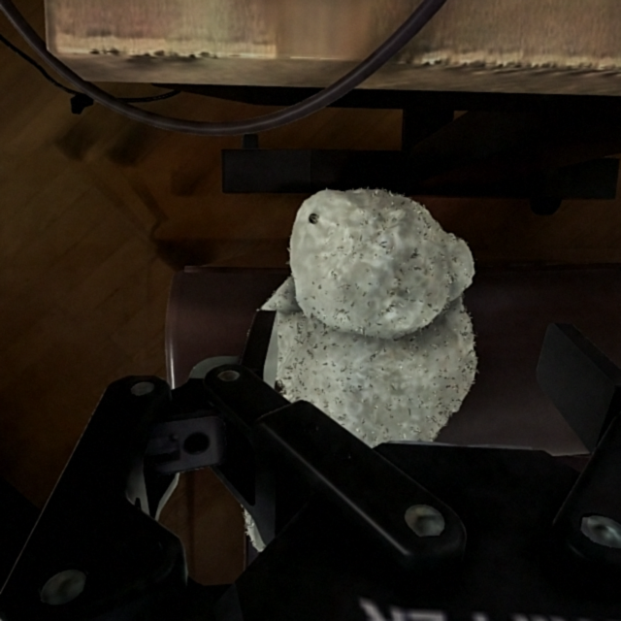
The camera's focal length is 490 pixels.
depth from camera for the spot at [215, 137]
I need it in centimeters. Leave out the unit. 85.6
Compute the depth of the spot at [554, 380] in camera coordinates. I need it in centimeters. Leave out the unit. 14.9
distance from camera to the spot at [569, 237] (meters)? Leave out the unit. 0.907
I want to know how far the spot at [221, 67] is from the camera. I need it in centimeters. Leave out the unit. 16.6
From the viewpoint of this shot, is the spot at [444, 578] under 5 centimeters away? no
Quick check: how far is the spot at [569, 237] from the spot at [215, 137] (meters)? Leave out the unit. 0.663
